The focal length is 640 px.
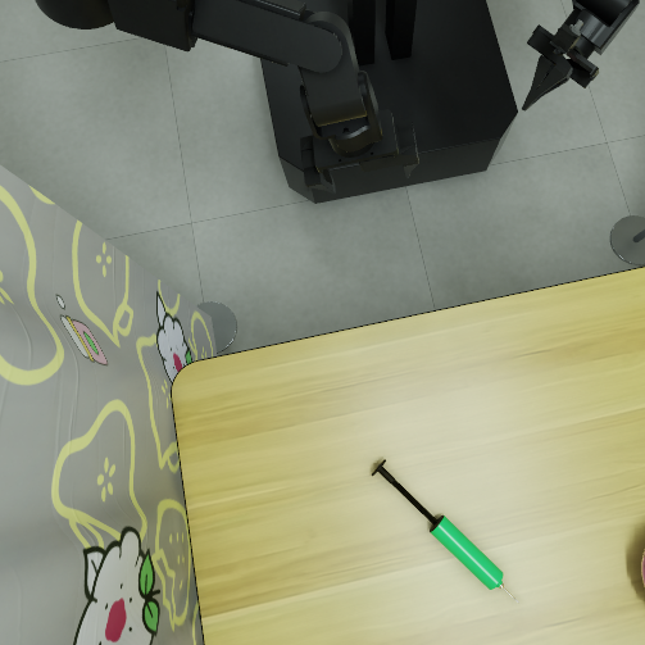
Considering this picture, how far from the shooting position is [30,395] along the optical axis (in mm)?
580

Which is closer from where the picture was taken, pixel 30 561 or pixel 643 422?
pixel 30 561

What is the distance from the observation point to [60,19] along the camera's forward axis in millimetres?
671

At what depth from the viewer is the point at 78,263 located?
76.6 centimetres

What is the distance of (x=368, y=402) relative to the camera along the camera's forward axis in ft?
3.12

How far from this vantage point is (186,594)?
91.7 cm

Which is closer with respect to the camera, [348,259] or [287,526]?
[287,526]

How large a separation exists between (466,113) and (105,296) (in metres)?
1.05

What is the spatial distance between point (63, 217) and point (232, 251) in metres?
1.06

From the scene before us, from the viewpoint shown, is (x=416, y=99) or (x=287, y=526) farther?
(x=416, y=99)

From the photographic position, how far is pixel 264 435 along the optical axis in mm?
956

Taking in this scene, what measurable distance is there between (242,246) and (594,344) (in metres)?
1.07

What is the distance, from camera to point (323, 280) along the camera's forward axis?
5.725ft

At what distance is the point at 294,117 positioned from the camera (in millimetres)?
1565

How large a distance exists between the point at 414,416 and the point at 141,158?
1253 mm

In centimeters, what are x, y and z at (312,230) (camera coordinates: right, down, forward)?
(-2.6, -25.6, 177.0)

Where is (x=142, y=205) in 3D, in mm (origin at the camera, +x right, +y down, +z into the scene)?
(-490, -326, 1816)
